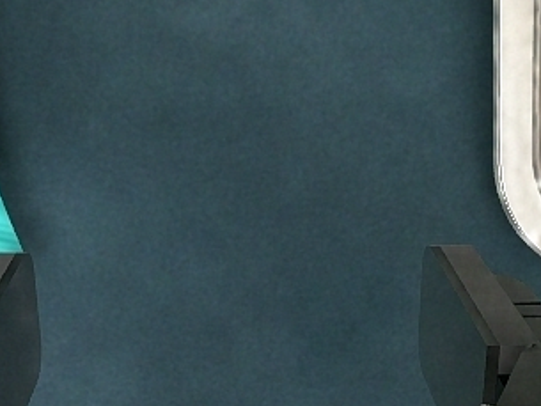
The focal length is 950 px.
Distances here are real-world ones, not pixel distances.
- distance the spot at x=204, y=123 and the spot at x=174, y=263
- distance from the spot at x=204, y=123 to the spot at x=174, y=263 is roughly 4.0cm
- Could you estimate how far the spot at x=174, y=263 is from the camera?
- The range from the camera to the spot at x=174, y=263 is 26.3cm.
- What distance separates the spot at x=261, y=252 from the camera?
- The spot at x=261, y=252 sits 26.5cm from the camera.
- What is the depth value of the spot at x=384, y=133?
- From where the picture was taken, the spot at x=384, y=133 is about 26.0cm away.
